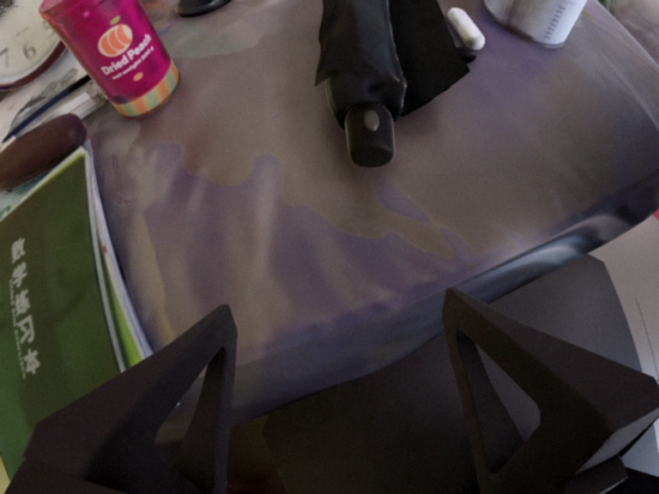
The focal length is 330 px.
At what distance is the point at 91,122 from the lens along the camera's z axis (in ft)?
0.977

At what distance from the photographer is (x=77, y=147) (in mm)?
259

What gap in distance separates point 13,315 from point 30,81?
0.349m

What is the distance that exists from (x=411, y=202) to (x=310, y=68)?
0.171 meters

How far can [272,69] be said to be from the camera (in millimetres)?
297

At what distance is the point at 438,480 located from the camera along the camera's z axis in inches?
14.11

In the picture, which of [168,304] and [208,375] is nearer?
[208,375]

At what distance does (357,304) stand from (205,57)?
1.007 feet

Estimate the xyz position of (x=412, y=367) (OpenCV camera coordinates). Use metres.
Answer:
(0.109, 0.159, 0.409)

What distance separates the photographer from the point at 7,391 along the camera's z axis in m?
0.174

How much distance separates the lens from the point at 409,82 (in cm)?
25.6

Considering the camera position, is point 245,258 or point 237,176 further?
point 237,176

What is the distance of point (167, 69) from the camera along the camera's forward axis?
27.2 centimetres

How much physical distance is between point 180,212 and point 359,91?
0.553 ft

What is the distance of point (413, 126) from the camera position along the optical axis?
0.879ft

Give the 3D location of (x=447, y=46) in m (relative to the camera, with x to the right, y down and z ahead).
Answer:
(0.102, -0.173, 0.239)

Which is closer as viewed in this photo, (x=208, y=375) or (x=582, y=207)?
(x=208, y=375)

